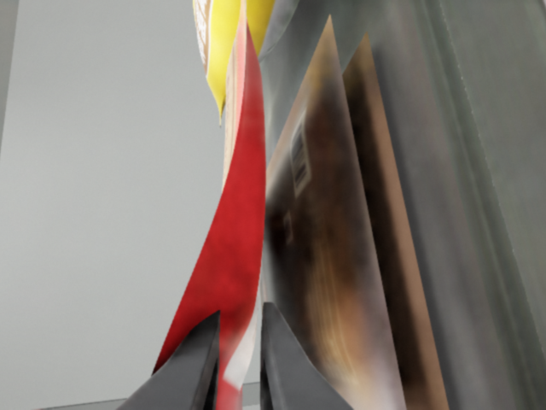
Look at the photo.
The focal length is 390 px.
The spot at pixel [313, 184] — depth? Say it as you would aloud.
eighteen centimetres
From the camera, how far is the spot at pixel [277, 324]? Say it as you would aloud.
nine centimetres
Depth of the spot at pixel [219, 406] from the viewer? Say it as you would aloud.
twelve centimetres
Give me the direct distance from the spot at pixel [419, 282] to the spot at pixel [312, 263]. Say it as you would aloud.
five centimetres
